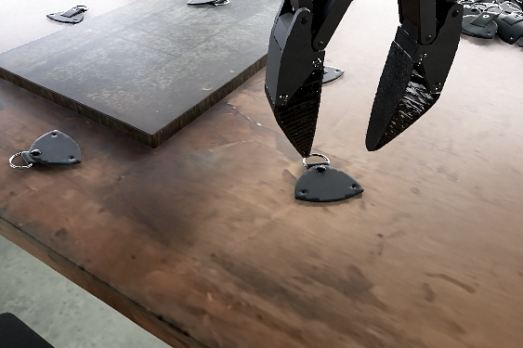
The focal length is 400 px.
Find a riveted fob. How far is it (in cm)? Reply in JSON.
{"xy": [316, 180], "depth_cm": 29.9}
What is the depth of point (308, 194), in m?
0.29
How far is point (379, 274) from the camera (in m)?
0.25
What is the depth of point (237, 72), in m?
0.39
